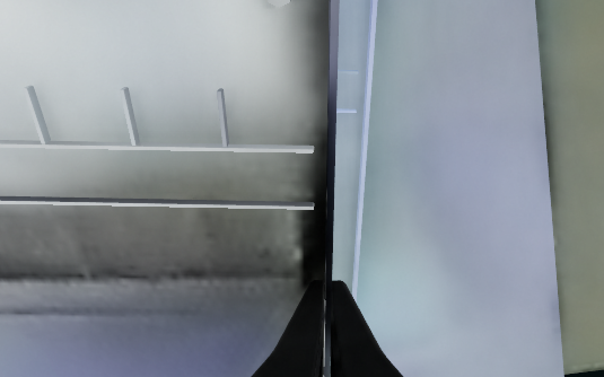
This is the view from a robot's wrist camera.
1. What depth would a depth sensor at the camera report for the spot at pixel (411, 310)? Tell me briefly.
Its depth is about 23.3 centimeters.
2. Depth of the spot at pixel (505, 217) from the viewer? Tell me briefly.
19.5 centimeters.
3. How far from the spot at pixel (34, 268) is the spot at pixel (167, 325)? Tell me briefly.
Approximately 3.6 centimeters.
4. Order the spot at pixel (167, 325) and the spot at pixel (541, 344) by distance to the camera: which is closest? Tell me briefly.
Pretty sure it's the spot at pixel (167, 325).
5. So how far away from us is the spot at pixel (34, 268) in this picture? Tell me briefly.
Around 11.0 centimeters.
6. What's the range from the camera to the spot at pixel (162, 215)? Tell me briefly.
It's about 9.9 centimeters away.
